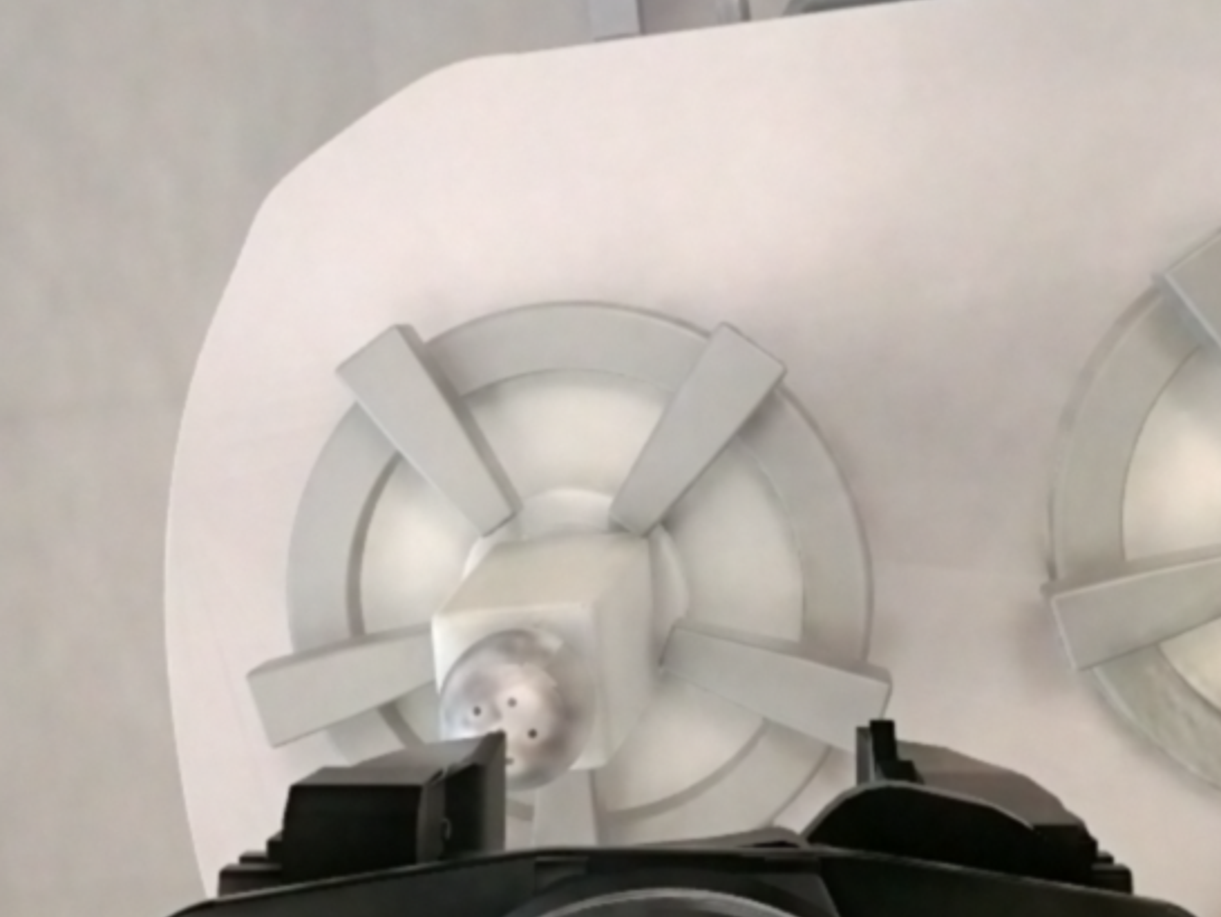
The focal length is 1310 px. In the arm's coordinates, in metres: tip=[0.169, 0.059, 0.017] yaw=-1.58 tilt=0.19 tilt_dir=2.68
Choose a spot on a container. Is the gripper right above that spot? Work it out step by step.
Container: pixel (562, 604)
Going straight down, the gripper lands at: (720, 660)
Error right in the image ≈ -0.024 m
Error up in the image ≈ 0.023 m
Image right, in the arm's axes = (cos(yaw), sin(yaw)) = (cos(-1.58), sin(-1.58)) = (-0.009, -1.000)
Image up, in the arm's axes = (-sin(yaw), cos(yaw)) = (1.000, -0.009)
Move = error right * image right + error up * image up = -0.024 * (-0.009, -1.000) + 0.023 * (1.000, -0.009) = (0.023, 0.024) m
Target = tip + move = (0.169, 0.059) + (0.023, 0.024) = (0.192, 0.083) m
Distance to move = sqrt(0.023^2 + 0.024^2) = 0.033 m
Lined up (within 0.02 m)? 0.033 >= 0.02, so no
